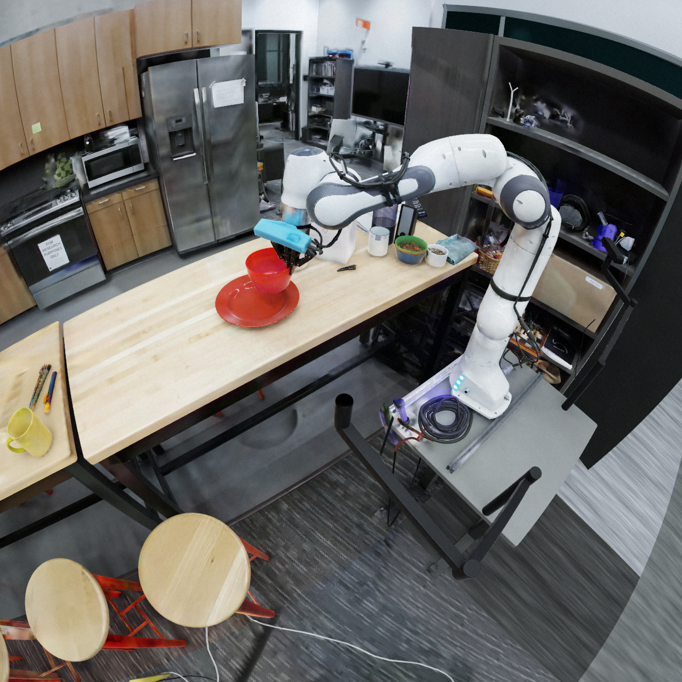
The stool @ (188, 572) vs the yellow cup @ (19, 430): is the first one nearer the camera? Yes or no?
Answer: no
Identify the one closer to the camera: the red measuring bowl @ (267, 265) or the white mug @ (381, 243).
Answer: It's the red measuring bowl.
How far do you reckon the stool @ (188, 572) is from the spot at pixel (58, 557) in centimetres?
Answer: ~119.1 centimeters
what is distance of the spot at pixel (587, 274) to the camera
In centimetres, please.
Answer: Approximately 128.7 centimeters.
